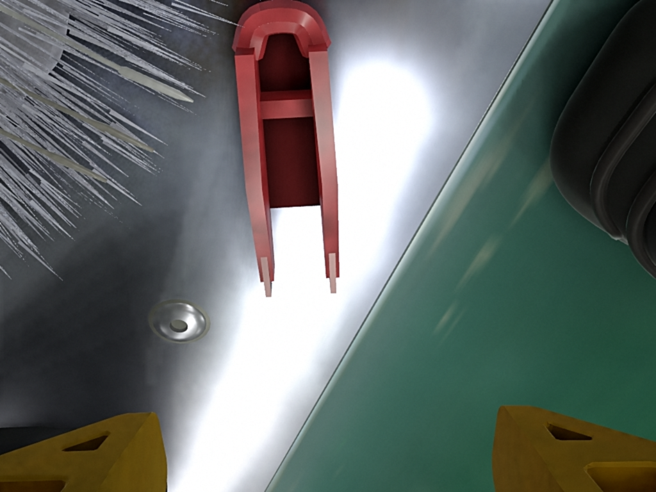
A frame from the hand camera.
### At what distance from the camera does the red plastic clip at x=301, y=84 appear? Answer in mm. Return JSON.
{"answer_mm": 131}

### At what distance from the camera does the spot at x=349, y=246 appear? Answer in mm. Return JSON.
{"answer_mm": 162}

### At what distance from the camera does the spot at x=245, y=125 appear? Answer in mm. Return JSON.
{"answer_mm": 125}

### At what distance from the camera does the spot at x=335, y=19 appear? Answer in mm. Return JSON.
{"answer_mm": 127}

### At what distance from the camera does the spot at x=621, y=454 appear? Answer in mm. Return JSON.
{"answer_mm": 74}

